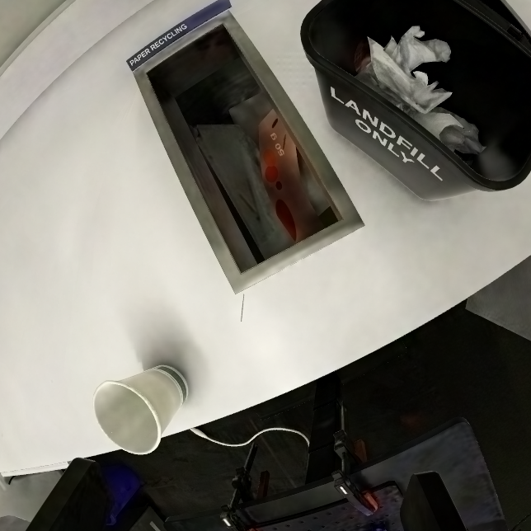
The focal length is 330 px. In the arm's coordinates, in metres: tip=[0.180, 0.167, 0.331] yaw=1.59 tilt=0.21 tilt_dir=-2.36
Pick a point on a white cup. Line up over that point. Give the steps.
White cup: pixel (147, 395)
Where the gripper would land: (313, 308)
Error right in the picture ≈ -0.160 m
Error up in the picture ≈ -0.083 m
Picture right, in the arm's axes = (cos(yaw), sin(yaw)) = (cos(1.59), sin(1.59)) = (-0.019, 1.000)
Picture up, in the arm's axes = (-sin(yaw), cos(yaw)) = (-1.000, -0.019)
Move = error right * picture right + error up * picture up = -0.160 * (-0.019, 1.000) + (-0.083) * (-1.000, -0.019) = (0.086, -0.158) m
Goal = tip + move = (0.180, 0.167) + (0.086, -0.158) = (0.266, 0.009) m
Distance to move = sqrt(0.086^2 + (-0.158)^2) = 0.180 m
Lined up to begin with (within 0.02 m)? 0.180 >= 0.02, so no
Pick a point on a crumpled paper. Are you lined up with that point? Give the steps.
Crumpled paper: pixel (402, 57)
Where the gripper would land: (313, 308)
Error right in the picture ≈ 0.086 m
Error up in the picture ≈ 0.229 m
Picture right, in the arm's axes = (cos(yaw), sin(yaw)) = (cos(1.59), sin(1.59)) = (-0.019, 1.000)
Picture up, in the arm's axes = (-sin(yaw), cos(yaw)) = (-1.000, -0.019)
Move = error right * picture right + error up * picture up = 0.086 * (-0.019, 1.000) + 0.229 * (-1.000, -0.019) = (-0.231, 0.082) m
Goal = tip + move = (0.180, 0.167) + (-0.231, 0.082) = (-0.051, 0.249) m
Distance to move = sqrt((-0.231)^2 + 0.082^2) = 0.245 m
Lined up (within 0.02 m)? 0.245 >= 0.02, so no
